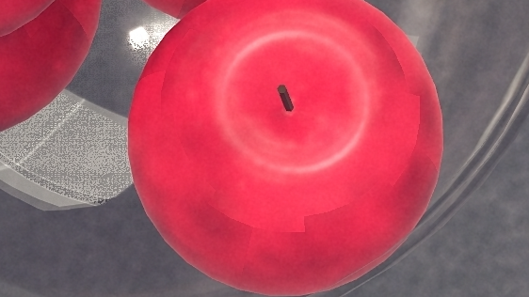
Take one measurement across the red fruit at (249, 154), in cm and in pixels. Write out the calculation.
Physical size: about 6.7 cm
Opposite edges: (148, 217), (418, 51)
Size in the image = sqrt((418 - 148)^2 + (217 - 51)^2) = 317 px
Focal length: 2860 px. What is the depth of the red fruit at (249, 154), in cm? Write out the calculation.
Distance from the camera = focal length * physical size / size in the image = 2860 * 6.7 / 317 = 60.4 cm
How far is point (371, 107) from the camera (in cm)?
59.2
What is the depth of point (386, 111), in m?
0.593
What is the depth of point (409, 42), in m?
0.611
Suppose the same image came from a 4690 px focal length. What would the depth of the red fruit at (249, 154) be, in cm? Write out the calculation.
Distance from the camera = focal length * physical size / size in the image = 4690 * 6.7 / 317 = 99.1 cm
